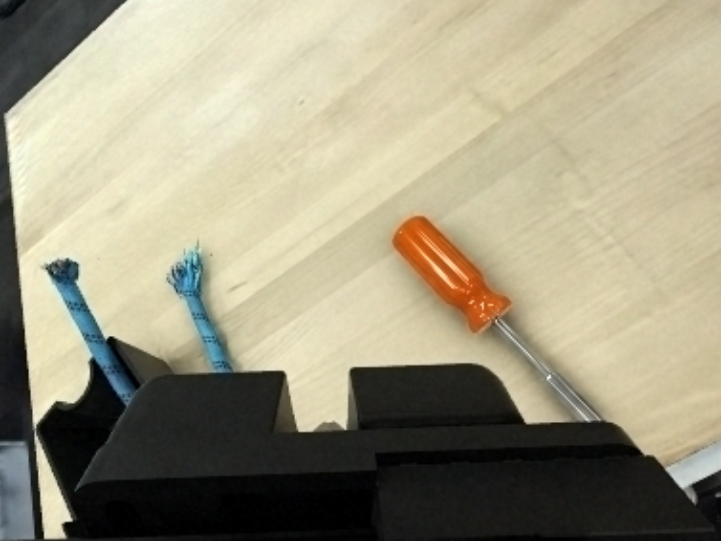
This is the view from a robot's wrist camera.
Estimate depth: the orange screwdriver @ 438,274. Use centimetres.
Around 25.1 centimeters.
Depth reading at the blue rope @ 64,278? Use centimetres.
Around 26.0 centimeters.
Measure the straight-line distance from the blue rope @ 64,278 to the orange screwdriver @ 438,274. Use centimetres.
Around 26.0 centimeters.
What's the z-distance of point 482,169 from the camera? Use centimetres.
Around 30.5 centimeters.
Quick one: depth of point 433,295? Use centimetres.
Around 27.9 centimeters.
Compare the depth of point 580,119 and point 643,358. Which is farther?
Point 580,119.
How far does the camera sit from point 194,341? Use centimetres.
Around 32.8 centimeters.
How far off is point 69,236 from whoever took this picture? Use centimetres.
Around 44.2 centimeters.
